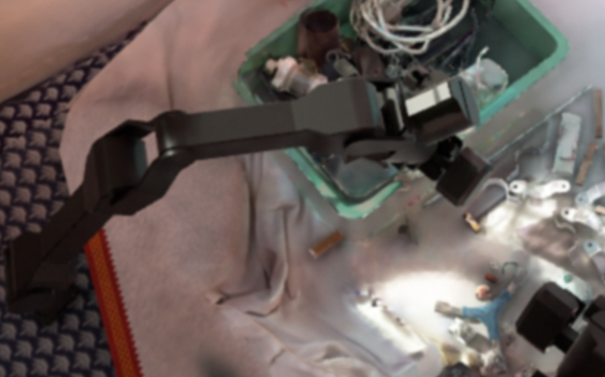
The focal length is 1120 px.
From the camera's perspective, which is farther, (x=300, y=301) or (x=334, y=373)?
(x=300, y=301)

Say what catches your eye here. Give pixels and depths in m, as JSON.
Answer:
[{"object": "saddle clip", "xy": [576, 216], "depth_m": 1.442}]

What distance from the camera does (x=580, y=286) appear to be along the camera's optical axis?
4.569 feet

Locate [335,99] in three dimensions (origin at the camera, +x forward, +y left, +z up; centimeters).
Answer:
(114.4, -3.4, 9.1)

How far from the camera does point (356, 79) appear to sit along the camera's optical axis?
115.1 cm

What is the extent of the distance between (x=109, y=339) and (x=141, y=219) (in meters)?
0.166

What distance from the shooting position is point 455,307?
1.417 m

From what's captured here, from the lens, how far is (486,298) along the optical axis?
1.421 metres

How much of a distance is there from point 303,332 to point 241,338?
85 mm

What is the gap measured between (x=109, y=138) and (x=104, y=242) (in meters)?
0.359

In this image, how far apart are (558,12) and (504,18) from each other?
7.8cm

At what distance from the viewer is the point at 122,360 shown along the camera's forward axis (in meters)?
1.449

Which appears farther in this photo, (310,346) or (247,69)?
(247,69)

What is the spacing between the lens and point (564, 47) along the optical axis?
1470 millimetres

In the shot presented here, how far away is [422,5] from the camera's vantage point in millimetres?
1590

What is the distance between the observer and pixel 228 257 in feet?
4.824

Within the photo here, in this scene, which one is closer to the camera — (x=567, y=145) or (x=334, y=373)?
(x=334, y=373)

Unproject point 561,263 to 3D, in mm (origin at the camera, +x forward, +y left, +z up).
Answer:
(1432, -334, -96)
